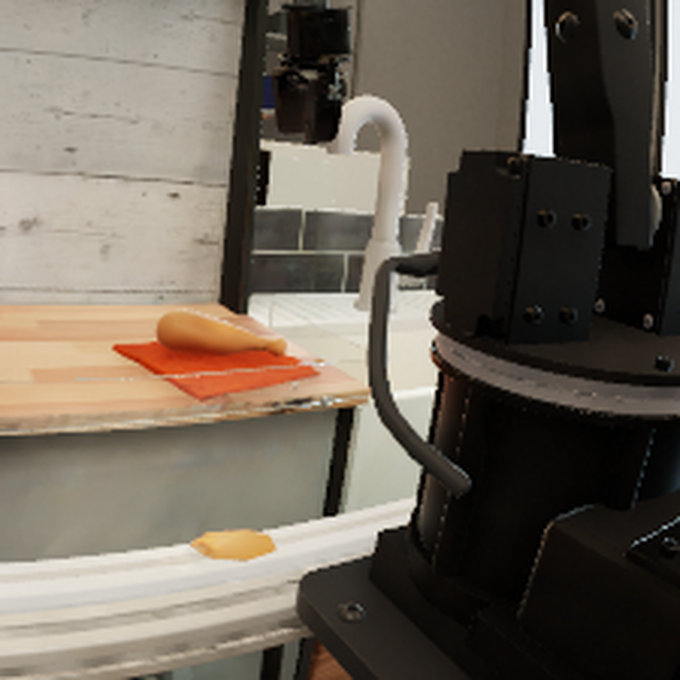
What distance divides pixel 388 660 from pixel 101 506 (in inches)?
10.25

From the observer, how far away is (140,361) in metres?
0.43

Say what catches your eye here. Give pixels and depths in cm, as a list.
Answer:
- chicken drumstick [182, 336]: 42.4 cm
- tap spout [391, 131]: 63.5 cm

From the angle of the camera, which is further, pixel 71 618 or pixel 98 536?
pixel 98 536

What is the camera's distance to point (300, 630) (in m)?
0.22

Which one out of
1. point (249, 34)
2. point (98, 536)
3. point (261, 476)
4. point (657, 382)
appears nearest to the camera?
point (657, 382)

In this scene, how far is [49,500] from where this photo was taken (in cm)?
36.1

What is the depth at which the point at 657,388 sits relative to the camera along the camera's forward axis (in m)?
0.14

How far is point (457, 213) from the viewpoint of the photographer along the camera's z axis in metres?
0.17

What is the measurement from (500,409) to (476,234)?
46mm

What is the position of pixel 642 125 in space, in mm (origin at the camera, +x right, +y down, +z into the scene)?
(90, -58, 166)

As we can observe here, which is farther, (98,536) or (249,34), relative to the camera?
(249,34)

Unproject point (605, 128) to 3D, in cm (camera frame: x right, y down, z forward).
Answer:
(7.7, -5.6, 16.4)

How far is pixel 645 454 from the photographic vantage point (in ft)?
0.49

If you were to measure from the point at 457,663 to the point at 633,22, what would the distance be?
0.19 metres

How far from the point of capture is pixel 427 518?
19.6 cm

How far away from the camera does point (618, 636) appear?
0.418ft

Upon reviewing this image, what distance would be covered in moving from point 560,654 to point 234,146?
54.9 centimetres
